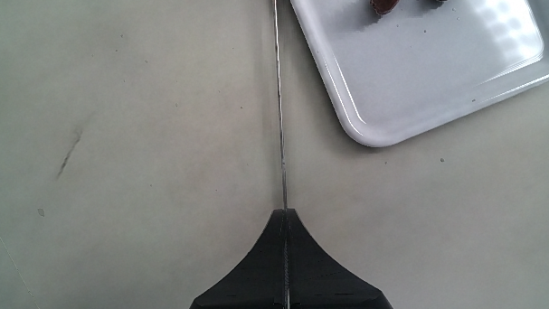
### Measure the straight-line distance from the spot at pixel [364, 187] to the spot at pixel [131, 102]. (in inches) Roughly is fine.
Around 8 in.

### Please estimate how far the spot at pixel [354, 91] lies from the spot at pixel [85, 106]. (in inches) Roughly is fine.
Around 9 in.

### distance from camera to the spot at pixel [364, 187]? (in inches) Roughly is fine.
Around 7 in.

